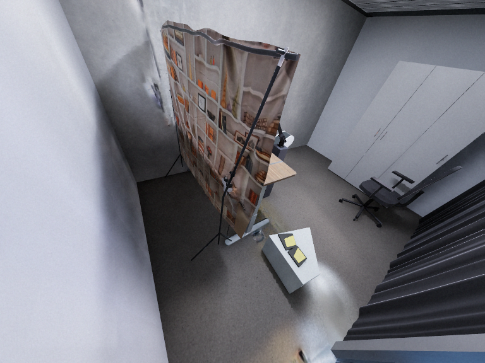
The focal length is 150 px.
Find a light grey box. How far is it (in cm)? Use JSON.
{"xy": [290, 267], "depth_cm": 131.4}
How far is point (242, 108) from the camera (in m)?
0.748
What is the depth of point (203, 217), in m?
1.904
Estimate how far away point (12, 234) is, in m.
0.280
